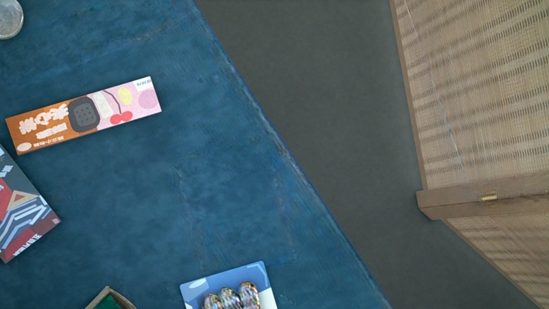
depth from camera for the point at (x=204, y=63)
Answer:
1.90 meters
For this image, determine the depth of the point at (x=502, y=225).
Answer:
2.36 meters
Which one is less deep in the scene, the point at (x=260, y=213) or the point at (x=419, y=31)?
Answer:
the point at (x=260, y=213)
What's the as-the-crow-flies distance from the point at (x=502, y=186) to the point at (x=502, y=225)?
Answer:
0.19 meters
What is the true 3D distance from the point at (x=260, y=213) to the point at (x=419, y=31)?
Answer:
0.74 meters
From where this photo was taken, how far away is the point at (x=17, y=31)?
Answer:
1.83 meters
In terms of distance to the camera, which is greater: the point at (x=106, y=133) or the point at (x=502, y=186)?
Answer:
the point at (x=502, y=186)
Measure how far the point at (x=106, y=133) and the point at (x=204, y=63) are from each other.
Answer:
0.17 meters
